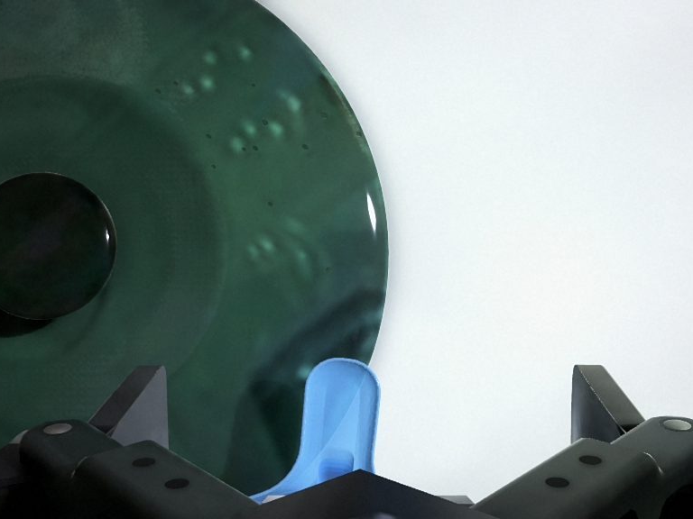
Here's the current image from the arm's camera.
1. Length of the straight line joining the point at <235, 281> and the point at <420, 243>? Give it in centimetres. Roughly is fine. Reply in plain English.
The segment joining the point at <235, 281> and the point at <420, 243> has a length of 7 cm.
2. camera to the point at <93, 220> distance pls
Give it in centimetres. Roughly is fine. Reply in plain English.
The picture puts the point at <93, 220> at a depth of 32 cm.
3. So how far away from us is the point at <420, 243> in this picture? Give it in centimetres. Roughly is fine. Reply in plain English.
Measured from the camera, the point at <420, 243> is 35 cm away.
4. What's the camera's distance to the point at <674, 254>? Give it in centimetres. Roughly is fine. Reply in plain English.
Along the camera's viewing axis, the point at <674, 254> is 35 cm out.
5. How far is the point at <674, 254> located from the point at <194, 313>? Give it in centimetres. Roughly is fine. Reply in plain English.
Straight-line distance, the point at <674, 254> to the point at <194, 313>: 19 cm.
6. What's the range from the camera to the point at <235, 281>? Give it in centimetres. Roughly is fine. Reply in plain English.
From the lens, the point at <235, 281> is about 34 cm away.
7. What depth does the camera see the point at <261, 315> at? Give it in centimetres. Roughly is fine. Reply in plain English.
Seen from the camera, the point at <261, 315> lies at a depth of 34 cm.
